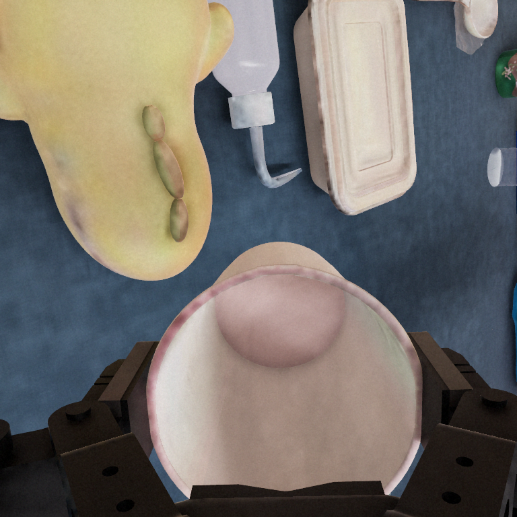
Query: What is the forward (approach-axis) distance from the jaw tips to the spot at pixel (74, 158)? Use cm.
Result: 11.6 cm along the approach axis.
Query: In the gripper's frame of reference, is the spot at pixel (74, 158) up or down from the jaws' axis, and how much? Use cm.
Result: It's 5.4 cm up in the gripper's frame.
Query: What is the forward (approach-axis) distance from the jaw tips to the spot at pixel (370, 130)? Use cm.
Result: 32.6 cm along the approach axis.
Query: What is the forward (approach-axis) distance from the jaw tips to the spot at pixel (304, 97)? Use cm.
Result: 31.5 cm along the approach axis.
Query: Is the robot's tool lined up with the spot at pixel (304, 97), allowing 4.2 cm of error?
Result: No
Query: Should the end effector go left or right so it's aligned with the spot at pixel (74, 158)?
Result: I'm going with left.
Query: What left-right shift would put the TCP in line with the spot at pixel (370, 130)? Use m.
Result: Just about 0.081 m right.
